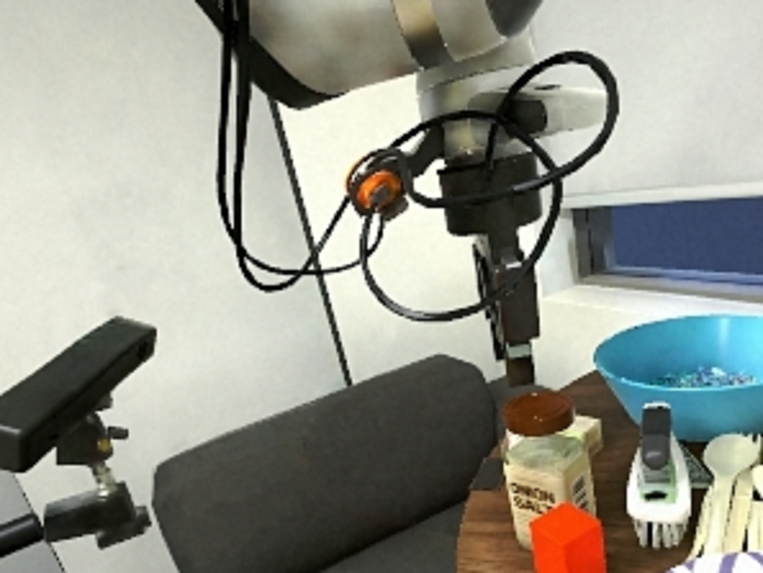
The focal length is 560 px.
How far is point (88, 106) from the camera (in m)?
1.377
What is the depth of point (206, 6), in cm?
28.4
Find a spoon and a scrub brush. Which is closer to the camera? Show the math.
Spoon: pixel (730, 448), depth: about 44.3 cm
Scrub brush: pixel (651, 502), depth: about 37.4 cm
Depths: 37.4 < 44.3
Answer: scrub brush
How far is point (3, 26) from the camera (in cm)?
127.5
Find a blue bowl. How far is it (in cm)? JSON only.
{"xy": [756, 337], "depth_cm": 52.8}
